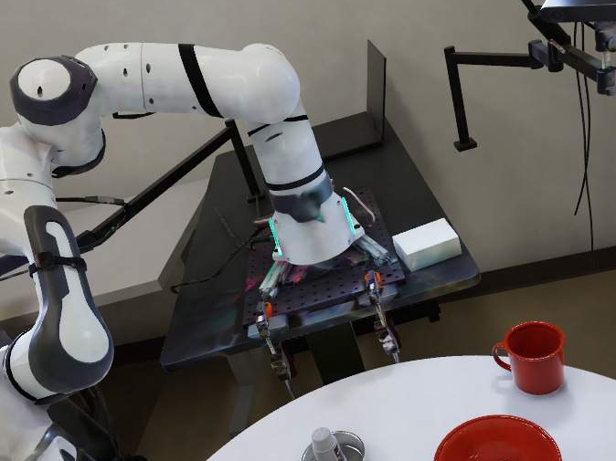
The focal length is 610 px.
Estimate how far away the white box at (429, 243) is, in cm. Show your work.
Physical size ≈ 12.0 cm
Opposite edges: (398, 255), (456, 234)
Size in pixels = √((456 − 398)² + (255 − 234)²) = 62 px
Depth = focal length × physical size / size in pixels = 610 × 12.0 / 62 = 118.1 cm
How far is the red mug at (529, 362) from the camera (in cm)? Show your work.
Physical size ≈ 11.1 cm
Opposite edges: (529, 322), (529, 394)
Size in pixels = 394 − 322 = 72 px
Depth = focal length × physical size / size in pixels = 610 × 11.1 / 72 = 94.0 cm
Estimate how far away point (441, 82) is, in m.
2.04
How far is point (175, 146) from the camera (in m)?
2.18
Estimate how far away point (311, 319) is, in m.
1.08
